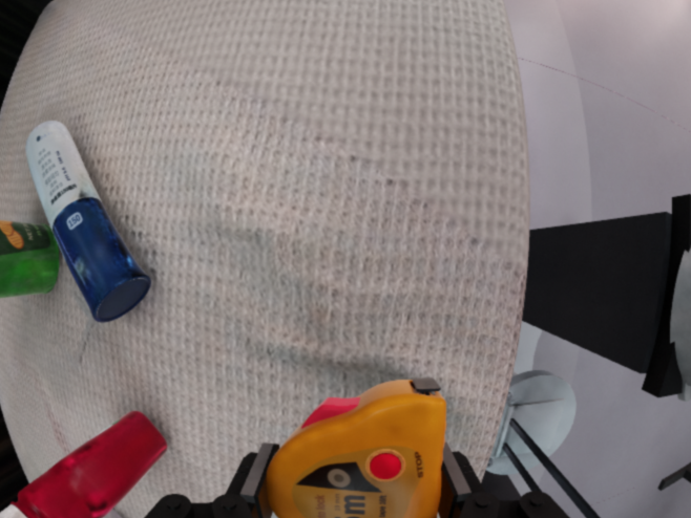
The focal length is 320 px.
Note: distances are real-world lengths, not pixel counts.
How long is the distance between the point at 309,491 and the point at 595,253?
0.346m

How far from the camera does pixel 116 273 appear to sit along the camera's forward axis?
0.498 feet

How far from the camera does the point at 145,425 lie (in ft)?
0.589

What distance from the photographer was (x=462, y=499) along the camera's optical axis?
8.3 cm

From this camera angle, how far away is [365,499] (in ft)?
0.293

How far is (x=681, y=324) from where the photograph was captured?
0.141 meters

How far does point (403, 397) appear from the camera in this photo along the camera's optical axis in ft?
0.317

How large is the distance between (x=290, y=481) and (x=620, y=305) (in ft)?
1.013

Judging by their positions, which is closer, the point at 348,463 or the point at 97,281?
the point at 348,463

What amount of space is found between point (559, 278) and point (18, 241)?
560 millimetres

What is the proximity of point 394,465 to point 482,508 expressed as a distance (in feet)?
0.112

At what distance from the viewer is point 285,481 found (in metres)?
0.093

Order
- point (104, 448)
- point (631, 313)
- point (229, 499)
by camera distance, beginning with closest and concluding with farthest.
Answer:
1. point (229, 499)
2. point (104, 448)
3. point (631, 313)

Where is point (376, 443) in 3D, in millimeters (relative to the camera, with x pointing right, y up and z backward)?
(10, -61, -92)

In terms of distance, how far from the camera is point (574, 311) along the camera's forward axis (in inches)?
11.48

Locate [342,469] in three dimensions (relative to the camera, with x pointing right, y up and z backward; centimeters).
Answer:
(-0.1, -7.3, -9.2)

